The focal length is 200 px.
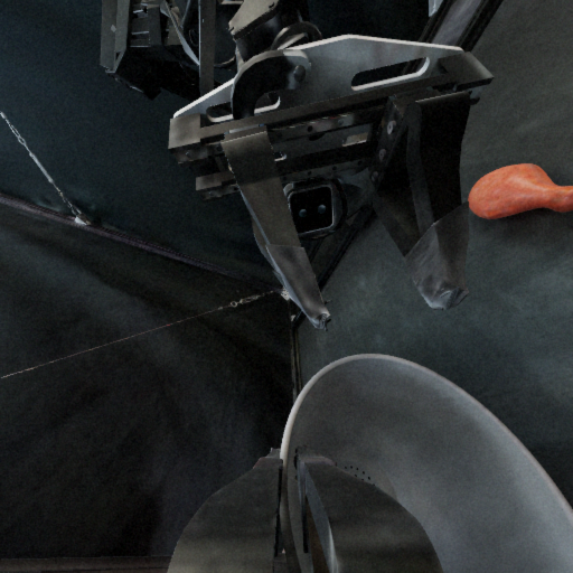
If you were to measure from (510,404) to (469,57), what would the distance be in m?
0.214

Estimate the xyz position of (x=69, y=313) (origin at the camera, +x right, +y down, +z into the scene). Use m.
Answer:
(-0.453, 0.057, 0.421)

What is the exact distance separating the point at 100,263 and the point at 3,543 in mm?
513

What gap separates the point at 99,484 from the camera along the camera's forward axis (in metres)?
0.265

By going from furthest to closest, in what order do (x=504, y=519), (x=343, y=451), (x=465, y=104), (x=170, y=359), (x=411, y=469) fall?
(x=170, y=359)
(x=343, y=451)
(x=411, y=469)
(x=504, y=519)
(x=465, y=104)

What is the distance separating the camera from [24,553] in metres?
0.211

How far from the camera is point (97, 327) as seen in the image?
1.389ft

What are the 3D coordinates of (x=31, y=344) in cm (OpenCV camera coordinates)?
(-43.7, 9.9, 34.5)

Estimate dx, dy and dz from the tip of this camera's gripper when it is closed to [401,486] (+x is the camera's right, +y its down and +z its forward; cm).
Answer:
(9.0, 6.6, 5.0)

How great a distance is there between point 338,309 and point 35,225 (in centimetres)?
84.5

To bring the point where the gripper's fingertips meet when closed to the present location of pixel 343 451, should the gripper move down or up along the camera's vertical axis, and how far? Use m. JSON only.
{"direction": "down", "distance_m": 0.054}

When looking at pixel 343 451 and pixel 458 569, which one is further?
pixel 343 451

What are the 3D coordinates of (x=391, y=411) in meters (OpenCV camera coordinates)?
(0.084, 0.100, 0.161)

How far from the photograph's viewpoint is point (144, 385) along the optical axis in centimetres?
36.5

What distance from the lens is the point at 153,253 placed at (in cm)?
65.7

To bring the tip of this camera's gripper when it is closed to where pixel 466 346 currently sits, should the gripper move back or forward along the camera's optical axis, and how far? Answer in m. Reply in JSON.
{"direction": "forward", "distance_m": 0.072}

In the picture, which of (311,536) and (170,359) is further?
(170,359)

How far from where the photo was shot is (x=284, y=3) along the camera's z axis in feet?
0.447

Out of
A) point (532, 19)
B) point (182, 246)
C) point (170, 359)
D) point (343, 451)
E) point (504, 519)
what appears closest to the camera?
point (504, 519)

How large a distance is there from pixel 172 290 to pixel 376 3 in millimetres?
794

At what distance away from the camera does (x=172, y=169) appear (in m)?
0.551

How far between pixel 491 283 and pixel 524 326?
4.3cm

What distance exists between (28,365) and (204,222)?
1.510 ft

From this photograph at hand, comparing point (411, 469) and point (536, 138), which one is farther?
point (536, 138)

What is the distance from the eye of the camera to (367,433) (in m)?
0.178

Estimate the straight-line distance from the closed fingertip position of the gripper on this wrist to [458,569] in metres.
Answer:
0.118

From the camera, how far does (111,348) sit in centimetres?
39.5
